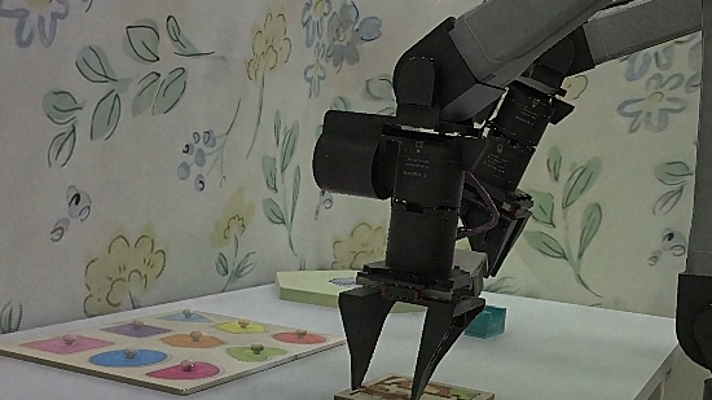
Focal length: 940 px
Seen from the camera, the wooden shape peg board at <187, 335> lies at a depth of 96.1 cm.
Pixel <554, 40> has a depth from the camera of 73.5 cm.
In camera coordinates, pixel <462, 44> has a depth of 73.5 cm.
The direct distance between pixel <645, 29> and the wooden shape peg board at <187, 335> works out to 59.2 cm.
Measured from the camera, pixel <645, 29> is 103.1 cm away.
